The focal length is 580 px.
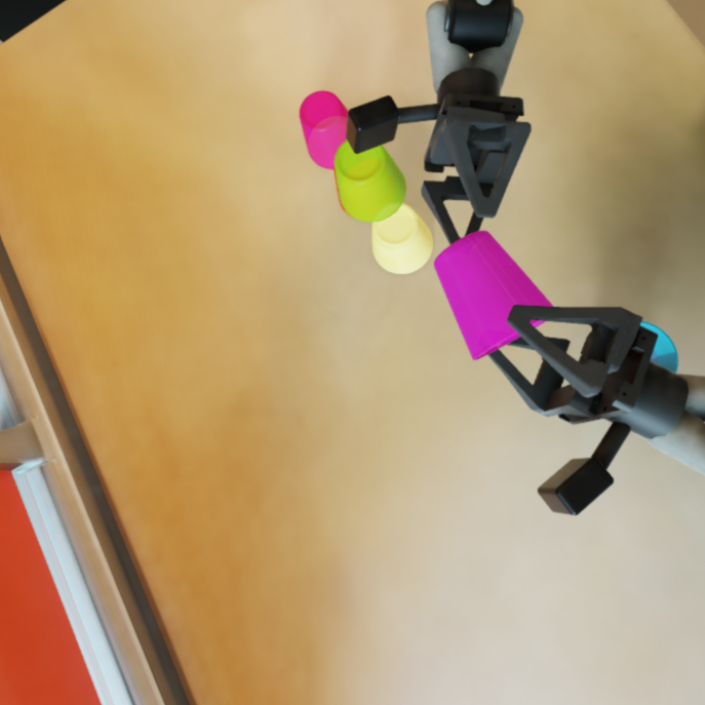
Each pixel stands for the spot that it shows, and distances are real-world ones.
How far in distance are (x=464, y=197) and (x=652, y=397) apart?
0.238m

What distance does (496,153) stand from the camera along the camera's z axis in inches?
19.22

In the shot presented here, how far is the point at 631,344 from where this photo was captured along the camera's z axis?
1.330 feet

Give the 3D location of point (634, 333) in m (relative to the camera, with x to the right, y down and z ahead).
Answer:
(0.199, -0.014, 0.407)

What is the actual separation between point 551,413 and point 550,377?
3.1 centimetres

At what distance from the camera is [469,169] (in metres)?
0.443

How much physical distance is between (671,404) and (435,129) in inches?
11.38

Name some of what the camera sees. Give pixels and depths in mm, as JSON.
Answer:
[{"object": "green plastic cup", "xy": [371, 189], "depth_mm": 573}, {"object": "purple plastic cup", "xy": [476, 308], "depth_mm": 443}, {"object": "yellow plastic cup", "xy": [396, 255], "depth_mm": 661}]

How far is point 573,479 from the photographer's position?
1.393 feet

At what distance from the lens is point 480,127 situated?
1.456 feet

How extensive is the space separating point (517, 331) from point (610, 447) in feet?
0.379

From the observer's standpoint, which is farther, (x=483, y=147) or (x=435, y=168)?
(x=435, y=168)

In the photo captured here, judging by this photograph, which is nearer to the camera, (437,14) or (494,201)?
(494,201)

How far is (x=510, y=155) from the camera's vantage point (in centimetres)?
44.2

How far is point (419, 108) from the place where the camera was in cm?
49.7

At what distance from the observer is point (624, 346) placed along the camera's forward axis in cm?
40.5

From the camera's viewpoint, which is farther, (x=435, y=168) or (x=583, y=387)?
(x=435, y=168)

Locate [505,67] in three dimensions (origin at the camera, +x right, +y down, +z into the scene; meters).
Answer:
(0.137, -0.255, 0.500)
